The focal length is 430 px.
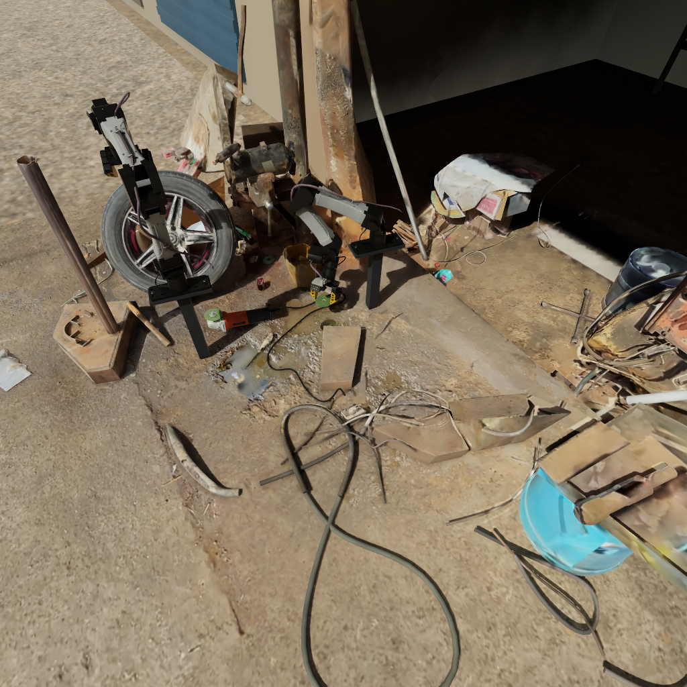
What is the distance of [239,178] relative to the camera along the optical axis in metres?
1.571

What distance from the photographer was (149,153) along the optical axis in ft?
4.539

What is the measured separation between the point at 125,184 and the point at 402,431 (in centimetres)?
110.5

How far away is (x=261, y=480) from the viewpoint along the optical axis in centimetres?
140.4

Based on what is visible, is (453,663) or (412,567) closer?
(453,663)

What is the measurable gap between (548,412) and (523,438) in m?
0.124

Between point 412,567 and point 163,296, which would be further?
point 163,296

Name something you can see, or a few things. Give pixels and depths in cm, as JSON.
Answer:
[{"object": "light brown block", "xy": [335, 346], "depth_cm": 172.3}, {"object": "dark metal cylinder", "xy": [250, 166], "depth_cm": 155.5}, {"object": "bench vise", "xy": [245, 198], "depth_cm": 174.6}, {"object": "brownish angular slab", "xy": [506, 412], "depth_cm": 142.1}]

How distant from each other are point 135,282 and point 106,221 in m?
0.258

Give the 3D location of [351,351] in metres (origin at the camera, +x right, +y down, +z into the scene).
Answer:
(0.034, 0.031, 1.709)

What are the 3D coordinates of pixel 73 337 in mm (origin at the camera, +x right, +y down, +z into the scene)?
(-1072, -25, 1687)

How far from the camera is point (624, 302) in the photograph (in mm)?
1962

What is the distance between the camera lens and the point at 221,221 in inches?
70.63

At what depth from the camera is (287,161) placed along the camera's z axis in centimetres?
160.5

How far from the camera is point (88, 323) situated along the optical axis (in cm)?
174.5

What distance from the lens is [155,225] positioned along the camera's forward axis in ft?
4.065

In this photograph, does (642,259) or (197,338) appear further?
(642,259)

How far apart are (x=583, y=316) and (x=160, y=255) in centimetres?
191.3
